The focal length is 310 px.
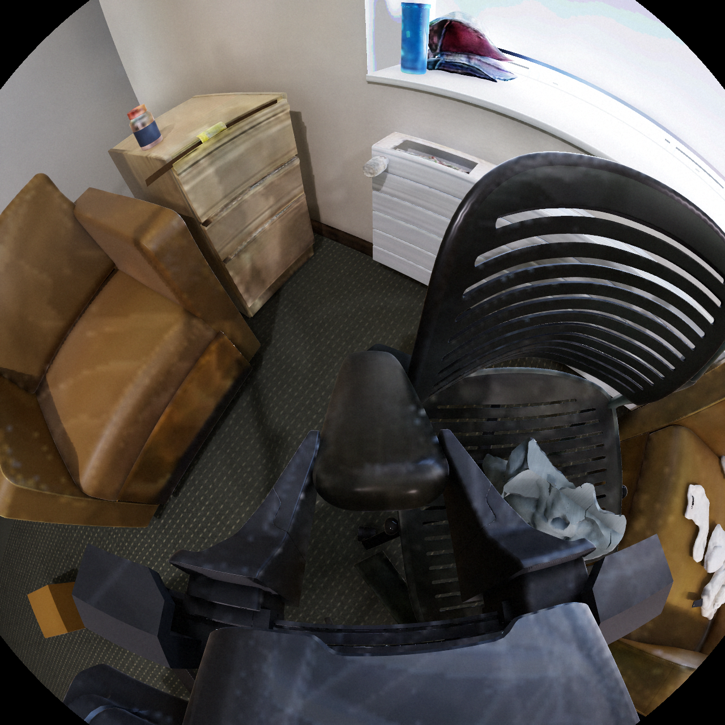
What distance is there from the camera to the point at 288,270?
120.3 centimetres

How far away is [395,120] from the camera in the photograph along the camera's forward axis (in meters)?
0.674

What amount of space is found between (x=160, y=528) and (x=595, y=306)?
1.319 meters

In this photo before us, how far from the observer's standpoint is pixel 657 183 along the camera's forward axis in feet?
0.591

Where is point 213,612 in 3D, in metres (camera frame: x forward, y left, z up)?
(0.064, 0.044, -0.074)

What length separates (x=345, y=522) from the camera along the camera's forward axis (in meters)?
0.861

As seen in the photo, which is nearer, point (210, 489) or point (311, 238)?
point (210, 489)

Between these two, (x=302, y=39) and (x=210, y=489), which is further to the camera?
(x=210, y=489)

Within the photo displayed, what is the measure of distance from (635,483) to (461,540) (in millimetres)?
888

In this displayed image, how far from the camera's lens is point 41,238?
20.64 inches

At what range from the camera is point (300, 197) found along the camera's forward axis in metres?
0.966

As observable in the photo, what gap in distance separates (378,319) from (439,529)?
818 mm

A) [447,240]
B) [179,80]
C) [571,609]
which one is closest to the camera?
[571,609]

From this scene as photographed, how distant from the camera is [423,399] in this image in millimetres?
358

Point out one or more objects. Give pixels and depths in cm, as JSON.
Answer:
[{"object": "dark red peaked cap", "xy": [469, 42], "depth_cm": 46.6}, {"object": "flat white sock", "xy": [691, 490], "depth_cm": 40.2}, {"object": "blue cylindrical container", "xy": [416, 60], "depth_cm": 53.0}, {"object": "jar", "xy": [145, 119], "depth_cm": 49.2}, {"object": "black office chair", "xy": [371, 395], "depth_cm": 16.5}]

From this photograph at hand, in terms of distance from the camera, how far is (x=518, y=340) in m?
0.370

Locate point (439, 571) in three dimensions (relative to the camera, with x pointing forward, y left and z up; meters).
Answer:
(0.410, -0.122, -0.333)

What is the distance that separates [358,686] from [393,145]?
86.6 centimetres
